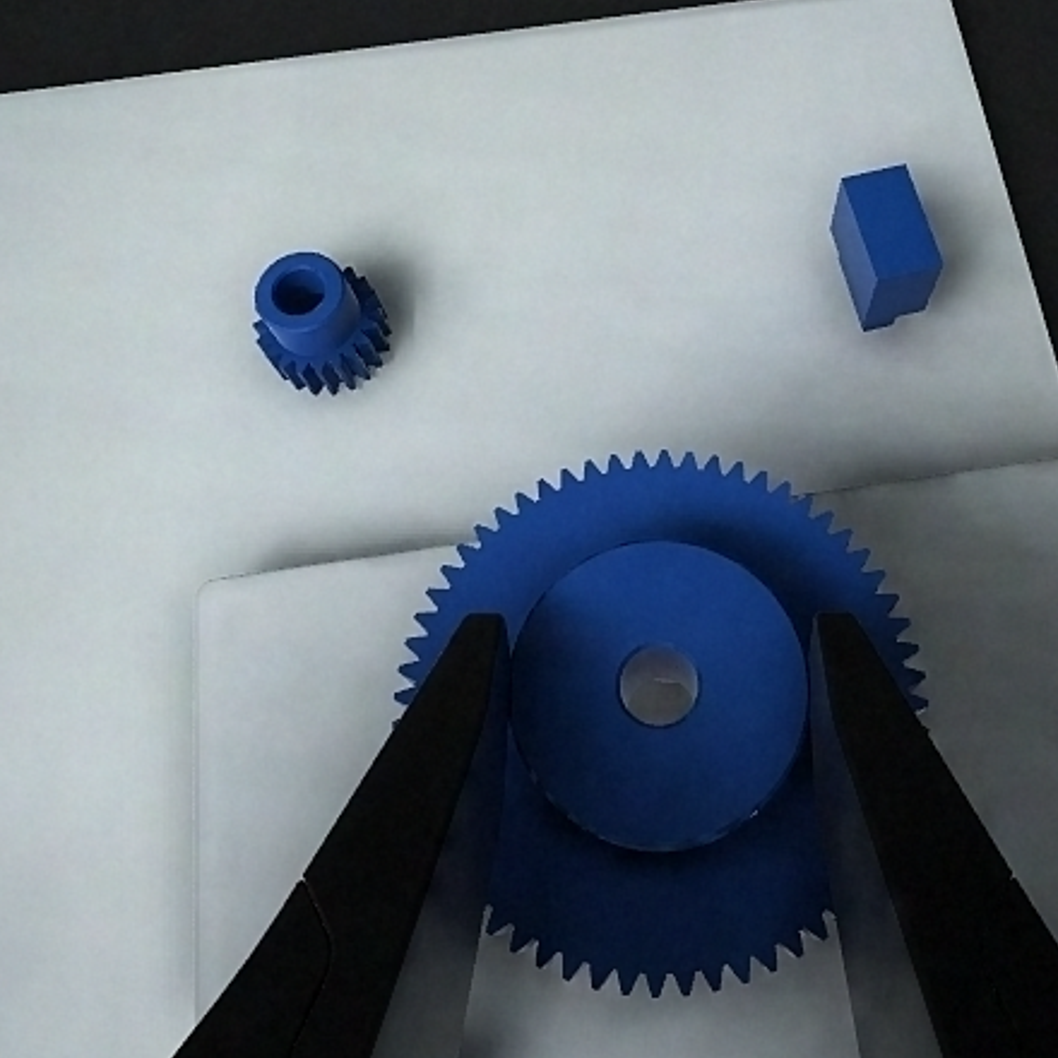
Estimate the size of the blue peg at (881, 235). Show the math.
Physical span ≈ 2.6 cm
Edges: (861, 173), (908, 314)
Apparent span = √((908 - 861)² + (314 - 173)²) = 149 px
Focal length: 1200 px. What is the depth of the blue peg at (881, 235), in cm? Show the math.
Depth = focal length × physical span / apparent span = 1200 × 2.6 / 149 = 20.9 cm
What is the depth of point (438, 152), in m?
0.239
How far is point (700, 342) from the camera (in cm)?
22.2
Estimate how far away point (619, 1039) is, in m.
0.168
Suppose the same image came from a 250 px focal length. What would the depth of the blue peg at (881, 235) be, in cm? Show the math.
Depth = focal length × physical span / apparent span = 250 × 2.6 / 149 = 4.4 cm
